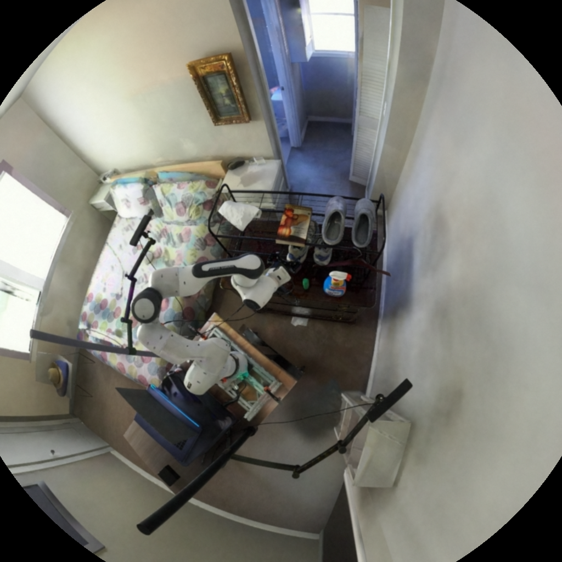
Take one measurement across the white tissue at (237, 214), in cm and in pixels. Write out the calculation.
True size ≈ 12.0 cm
Opposite edges: (231, 223), (246, 204)
Size in the image = √((246 - 231)² + (223 - 204)²) = 24 px
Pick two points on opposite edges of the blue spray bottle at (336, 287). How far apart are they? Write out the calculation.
True size ≈ 11.5 cm
Opposite edges: (323, 284), (345, 289)
Size in the image = √((345 - 323)² + (289 - 284)²) = 23 px
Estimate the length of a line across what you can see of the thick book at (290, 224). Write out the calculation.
True size ≈ 13.3 cm
Opposite edges: (280, 222), (308, 228)
Size in the image = √((308 - 280)² + (228 - 222)²) = 29 px
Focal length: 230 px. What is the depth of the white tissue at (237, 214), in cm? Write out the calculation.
Depth = focal length × true size / size in the image = 230 × 12.0 / 24 = 115.0 cm
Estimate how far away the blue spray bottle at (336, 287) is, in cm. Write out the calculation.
Depth = focal length × true size / size in the image = 230 × 11.5 / 23 = 115.0 cm
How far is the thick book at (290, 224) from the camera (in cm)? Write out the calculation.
Depth = focal length × true size / size in the image = 230 × 13.3 / 29 = 105.5 cm
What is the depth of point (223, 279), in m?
1.36
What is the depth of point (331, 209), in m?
0.94
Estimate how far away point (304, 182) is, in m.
2.46
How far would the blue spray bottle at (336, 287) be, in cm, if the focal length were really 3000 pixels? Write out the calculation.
Depth = focal length × true size / size in the image = 3000 × 11.5 / 23 = 1500.0 cm
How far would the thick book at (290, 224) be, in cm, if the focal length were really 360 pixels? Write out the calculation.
Depth = focal length × true size / size in the image = 360 × 13.3 / 29 = 165.1 cm
